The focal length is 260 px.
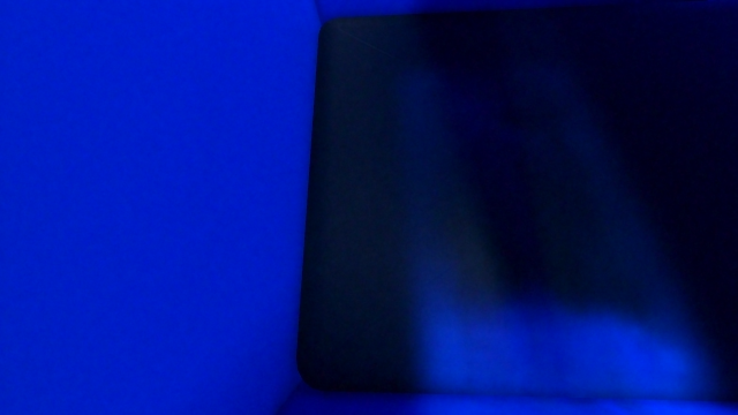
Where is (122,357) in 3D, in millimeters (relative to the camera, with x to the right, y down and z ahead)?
(-75, 46, 78)

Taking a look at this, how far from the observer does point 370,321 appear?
0.217m

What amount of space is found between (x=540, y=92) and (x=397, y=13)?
0.187 meters

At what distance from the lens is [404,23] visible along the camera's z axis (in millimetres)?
299

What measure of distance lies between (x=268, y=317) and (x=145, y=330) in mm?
91

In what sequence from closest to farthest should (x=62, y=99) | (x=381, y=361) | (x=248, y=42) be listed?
(x=62, y=99)
(x=248, y=42)
(x=381, y=361)

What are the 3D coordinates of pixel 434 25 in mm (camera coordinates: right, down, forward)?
(75, -208, 295)

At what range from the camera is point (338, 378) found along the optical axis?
209 mm

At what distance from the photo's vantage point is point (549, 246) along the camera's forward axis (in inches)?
8.87

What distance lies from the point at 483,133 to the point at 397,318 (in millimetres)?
195

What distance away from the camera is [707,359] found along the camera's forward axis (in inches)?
7.79

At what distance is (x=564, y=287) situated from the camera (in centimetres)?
21.6

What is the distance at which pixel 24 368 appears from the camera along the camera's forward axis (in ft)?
0.188

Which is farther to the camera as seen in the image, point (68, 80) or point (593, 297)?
point (593, 297)

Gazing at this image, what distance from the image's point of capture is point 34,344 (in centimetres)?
5.9

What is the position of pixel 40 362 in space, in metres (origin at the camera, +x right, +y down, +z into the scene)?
(-0.077, 0.036, 0.060)

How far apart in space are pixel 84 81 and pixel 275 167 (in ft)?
0.380

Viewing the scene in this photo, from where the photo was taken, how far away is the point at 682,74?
263mm

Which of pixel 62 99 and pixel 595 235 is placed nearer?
pixel 62 99

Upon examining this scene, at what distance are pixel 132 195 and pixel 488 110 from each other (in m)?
0.284

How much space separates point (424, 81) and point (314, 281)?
0.767 ft

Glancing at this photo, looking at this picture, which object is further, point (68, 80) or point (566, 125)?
point (566, 125)

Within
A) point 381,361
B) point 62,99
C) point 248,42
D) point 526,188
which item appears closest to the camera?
point 62,99
